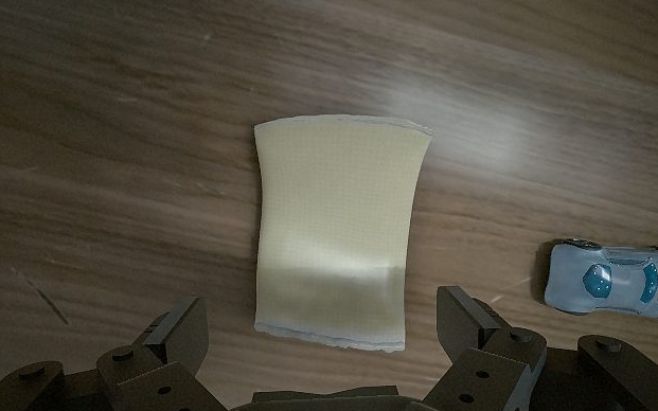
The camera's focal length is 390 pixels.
Operator: Between the surface at (445,215) and the surface at (39,395), which is further from where the shot was taken? Format: JSON
Robot: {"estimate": "surface at (445,215)"}
Operator: Let me know the depth of the surface at (444,107). Use inches. Format: JSON
Robot: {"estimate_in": 7.2}
Operator: What's the distance from my viewpoint to the toy car @ (608,270)? Use inches. Format: JSON
Robot: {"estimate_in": 6.9}
Operator: Please determine how far apart the surface at (94,247) and the toy car @ (608,270) are. Use inches. Format: JSON
Robot: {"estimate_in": 9.4}
